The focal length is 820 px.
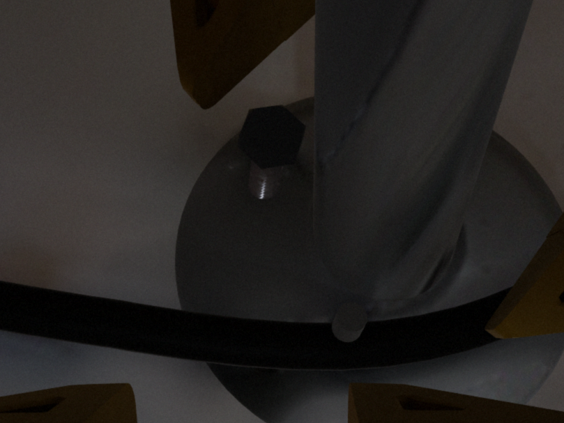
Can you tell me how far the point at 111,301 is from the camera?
0.132 metres

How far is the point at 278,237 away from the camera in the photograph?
151 millimetres

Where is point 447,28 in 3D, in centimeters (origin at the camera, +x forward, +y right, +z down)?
(8.5, 1.7, -1.9)

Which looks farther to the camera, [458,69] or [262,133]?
[262,133]

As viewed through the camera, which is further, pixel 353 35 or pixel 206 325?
pixel 206 325

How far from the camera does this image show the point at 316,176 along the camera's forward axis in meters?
0.127

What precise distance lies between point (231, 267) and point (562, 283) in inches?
2.31

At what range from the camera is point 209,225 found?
153mm

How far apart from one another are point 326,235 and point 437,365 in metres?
0.030

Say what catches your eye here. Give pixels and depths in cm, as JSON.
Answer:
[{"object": "bolt", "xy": [278, 141], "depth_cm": 13.8}, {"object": "black cable", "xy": [263, 348], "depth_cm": 13.1}]

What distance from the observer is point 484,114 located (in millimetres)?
102

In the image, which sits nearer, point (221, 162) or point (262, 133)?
point (262, 133)

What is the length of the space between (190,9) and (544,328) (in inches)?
2.79

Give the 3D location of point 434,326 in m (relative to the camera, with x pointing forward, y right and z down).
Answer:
(0.136, 0.025, 0.019)

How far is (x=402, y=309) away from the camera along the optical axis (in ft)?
0.468

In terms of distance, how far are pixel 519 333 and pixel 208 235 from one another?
0.060m

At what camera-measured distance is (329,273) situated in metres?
0.143

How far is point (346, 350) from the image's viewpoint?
0.132 m
